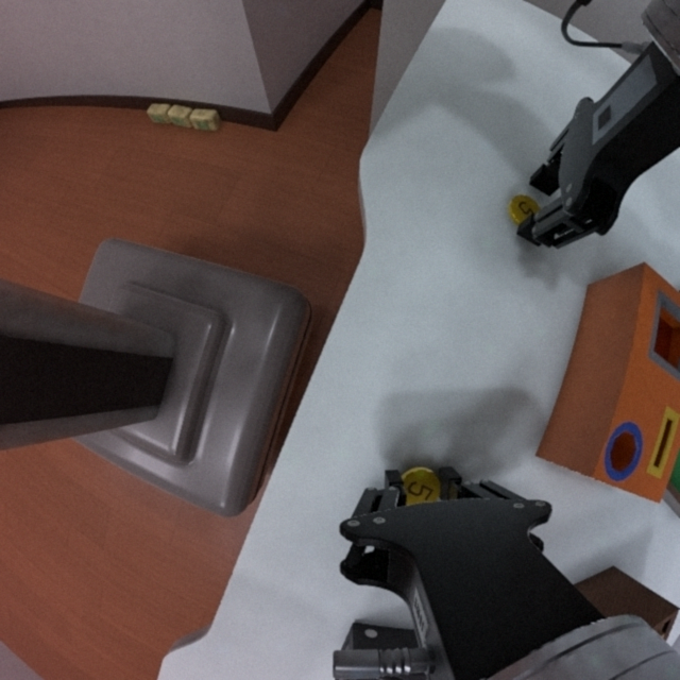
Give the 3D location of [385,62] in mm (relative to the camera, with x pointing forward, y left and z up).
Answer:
(542, -92, 566)

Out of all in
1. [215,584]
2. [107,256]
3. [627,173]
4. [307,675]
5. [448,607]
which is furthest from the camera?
[215,584]

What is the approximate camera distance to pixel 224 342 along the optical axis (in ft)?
2.037

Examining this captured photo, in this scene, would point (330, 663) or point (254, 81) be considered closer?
point (330, 663)

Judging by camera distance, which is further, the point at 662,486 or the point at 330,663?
the point at 330,663

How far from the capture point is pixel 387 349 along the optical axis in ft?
0.652

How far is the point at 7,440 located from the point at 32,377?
74 mm

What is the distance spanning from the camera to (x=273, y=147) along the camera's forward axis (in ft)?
3.309

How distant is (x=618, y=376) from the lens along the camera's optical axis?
141mm

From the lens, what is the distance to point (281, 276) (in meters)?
0.962

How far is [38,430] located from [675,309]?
1.879 ft

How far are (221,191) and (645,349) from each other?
1122 mm

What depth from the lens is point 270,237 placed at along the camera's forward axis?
0.974m

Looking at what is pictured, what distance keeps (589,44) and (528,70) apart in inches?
7.53

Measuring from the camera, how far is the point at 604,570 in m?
0.179

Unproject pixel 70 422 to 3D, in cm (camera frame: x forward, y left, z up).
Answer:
(33.3, 33.7, -10.3)

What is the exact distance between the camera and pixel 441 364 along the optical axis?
0.648 feet
